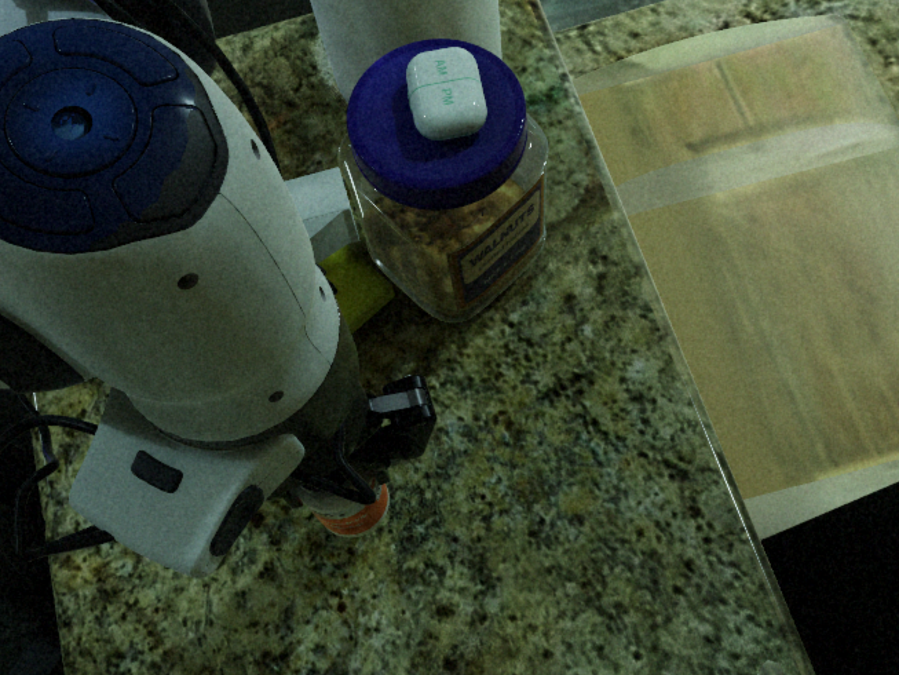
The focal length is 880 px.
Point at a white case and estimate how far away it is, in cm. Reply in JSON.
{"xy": [455, 98], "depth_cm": 52.8}
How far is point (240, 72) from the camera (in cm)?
78.2
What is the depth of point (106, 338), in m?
0.247
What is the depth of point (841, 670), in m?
0.629
